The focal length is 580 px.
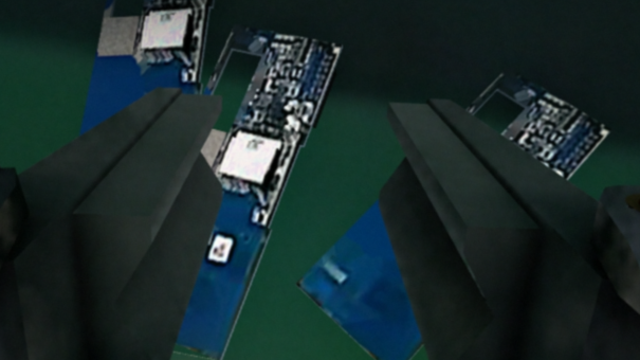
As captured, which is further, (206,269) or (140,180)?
(206,269)

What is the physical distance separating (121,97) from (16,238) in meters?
0.14

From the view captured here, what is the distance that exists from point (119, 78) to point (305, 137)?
6.1 cm

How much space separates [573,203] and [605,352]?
0.062ft

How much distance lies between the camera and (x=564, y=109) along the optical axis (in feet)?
0.59

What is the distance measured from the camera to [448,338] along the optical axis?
2.64 inches

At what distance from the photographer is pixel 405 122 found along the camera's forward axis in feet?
0.31

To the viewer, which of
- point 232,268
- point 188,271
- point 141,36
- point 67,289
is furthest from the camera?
point 141,36

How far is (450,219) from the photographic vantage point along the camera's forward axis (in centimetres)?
6.4

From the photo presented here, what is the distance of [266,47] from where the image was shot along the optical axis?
0.596ft

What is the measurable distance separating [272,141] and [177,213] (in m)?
0.08

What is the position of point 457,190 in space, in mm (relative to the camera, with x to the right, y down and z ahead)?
(16, 1, 67)

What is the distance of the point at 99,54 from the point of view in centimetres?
18.1

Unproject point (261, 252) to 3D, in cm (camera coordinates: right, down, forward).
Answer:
(-1.6, 2.0, 15.7)

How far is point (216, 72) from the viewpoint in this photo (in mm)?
182

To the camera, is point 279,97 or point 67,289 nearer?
point 67,289

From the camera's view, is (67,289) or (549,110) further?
(549,110)

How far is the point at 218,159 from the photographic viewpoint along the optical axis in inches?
6.70

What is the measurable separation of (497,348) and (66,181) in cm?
5.0

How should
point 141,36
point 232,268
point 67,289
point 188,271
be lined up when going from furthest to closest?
point 141,36 → point 232,268 → point 188,271 → point 67,289

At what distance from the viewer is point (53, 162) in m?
0.07

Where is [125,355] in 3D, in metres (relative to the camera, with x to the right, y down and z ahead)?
(-0.021, 0.019, 0.062)
